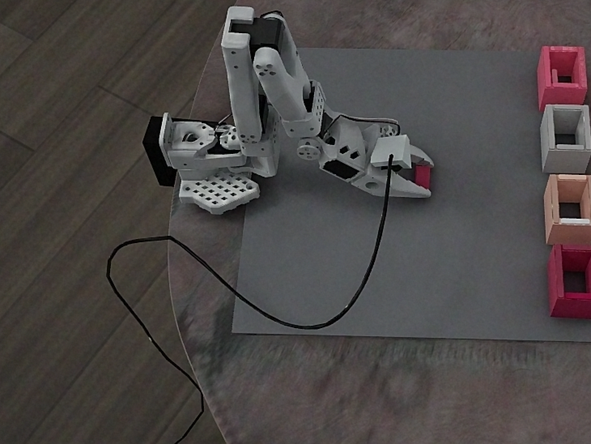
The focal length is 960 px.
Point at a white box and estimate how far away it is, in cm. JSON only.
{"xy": [561, 122], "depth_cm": 110.7}
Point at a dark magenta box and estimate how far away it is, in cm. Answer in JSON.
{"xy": [571, 300], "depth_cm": 97.5}
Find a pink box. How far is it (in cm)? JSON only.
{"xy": [550, 92], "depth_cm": 111.0}
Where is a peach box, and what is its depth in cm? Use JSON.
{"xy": [577, 232], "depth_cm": 102.7}
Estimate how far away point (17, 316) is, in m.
1.839
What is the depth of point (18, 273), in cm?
188.4
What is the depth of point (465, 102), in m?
1.151
